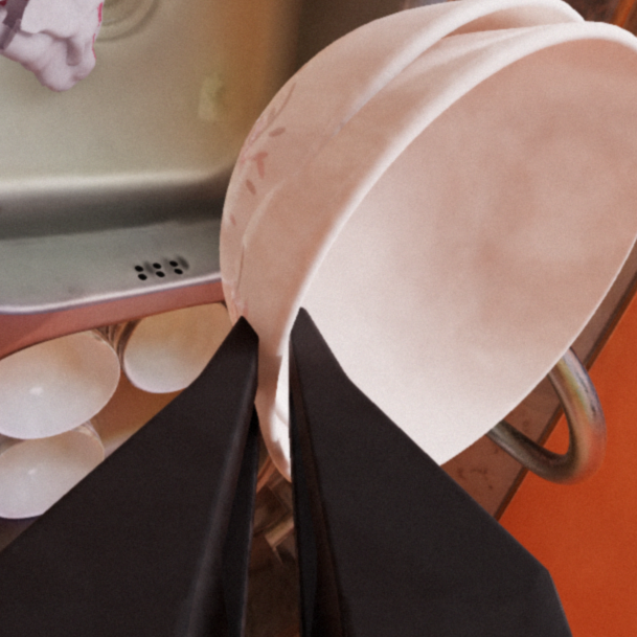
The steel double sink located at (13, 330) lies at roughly 15.3 in from the camera.
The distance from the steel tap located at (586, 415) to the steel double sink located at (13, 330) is 14.3 in.
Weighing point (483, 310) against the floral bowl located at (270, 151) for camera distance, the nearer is the floral bowl located at (270, 151).
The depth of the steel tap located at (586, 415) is 11.1 in.
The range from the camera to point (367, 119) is 3.6 in.
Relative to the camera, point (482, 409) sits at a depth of 6.8 in.
